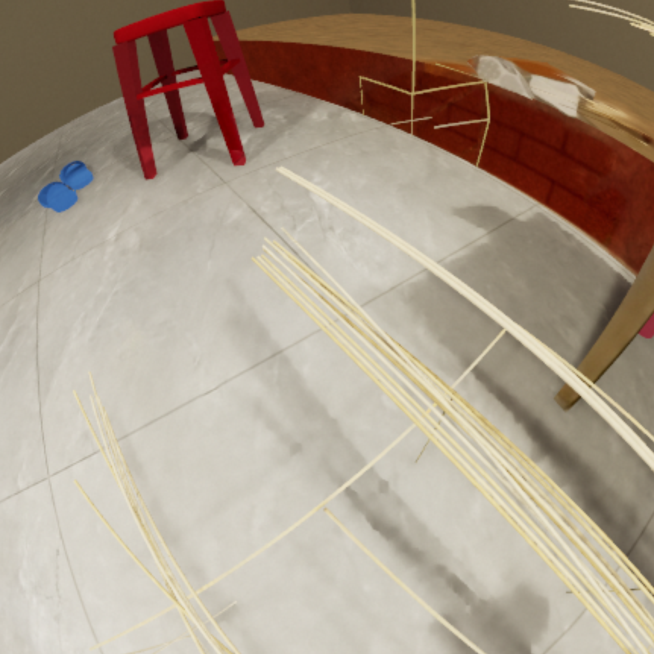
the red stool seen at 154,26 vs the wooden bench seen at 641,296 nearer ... The wooden bench.
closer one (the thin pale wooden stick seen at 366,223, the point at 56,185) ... The thin pale wooden stick seen at 366,223.
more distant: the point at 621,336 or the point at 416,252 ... The point at 621,336.
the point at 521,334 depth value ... 7 inches.
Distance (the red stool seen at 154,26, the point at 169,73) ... 11 inches.
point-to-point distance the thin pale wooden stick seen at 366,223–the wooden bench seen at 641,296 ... 11 inches.
